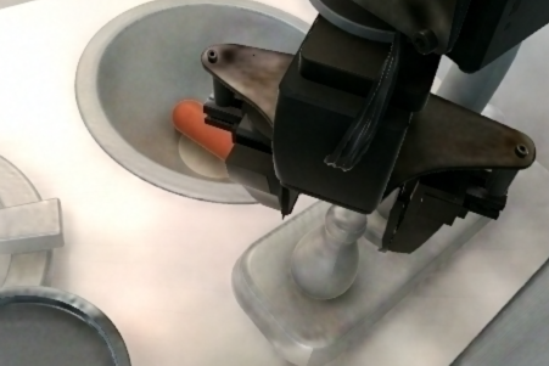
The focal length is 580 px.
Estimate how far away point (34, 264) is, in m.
0.23
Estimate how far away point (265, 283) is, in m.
0.24
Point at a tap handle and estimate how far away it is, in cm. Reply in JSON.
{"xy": [317, 252], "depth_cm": 22.5}
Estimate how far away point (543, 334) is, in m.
0.11
